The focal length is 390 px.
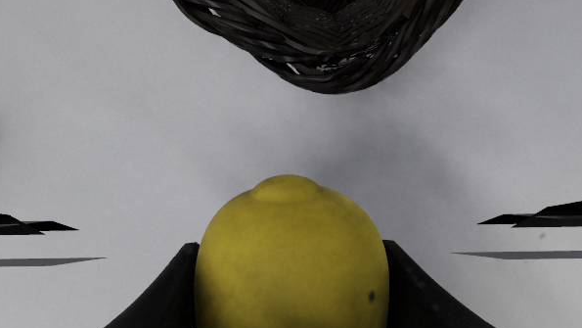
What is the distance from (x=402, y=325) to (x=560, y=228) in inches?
7.13

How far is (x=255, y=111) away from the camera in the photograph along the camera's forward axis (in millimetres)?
230

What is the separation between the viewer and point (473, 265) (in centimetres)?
24.6

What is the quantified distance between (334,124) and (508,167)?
0.340 feet

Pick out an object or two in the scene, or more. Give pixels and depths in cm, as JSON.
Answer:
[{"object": "lemon", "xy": [322, 309], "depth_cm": 9.7}]

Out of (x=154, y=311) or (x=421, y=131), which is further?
(x=421, y=131)

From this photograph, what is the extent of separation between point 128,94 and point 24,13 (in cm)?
7.3

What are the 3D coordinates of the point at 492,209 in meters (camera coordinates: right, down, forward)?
(0.120, 0.027, 0.238)

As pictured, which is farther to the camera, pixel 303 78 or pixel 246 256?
pixel 303 78

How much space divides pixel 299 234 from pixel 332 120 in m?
0.138

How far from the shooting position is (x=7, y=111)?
0.234 metres

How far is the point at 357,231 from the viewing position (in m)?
0.108

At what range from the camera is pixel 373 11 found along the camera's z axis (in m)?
0.157

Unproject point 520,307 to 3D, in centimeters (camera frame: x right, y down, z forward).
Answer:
(14.5, 9.1, 25.1)

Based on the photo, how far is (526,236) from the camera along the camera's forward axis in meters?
0.241

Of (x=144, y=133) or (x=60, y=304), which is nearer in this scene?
(x=144, y=133)

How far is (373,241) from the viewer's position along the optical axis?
0.111 meters

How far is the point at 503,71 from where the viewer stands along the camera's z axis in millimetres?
222
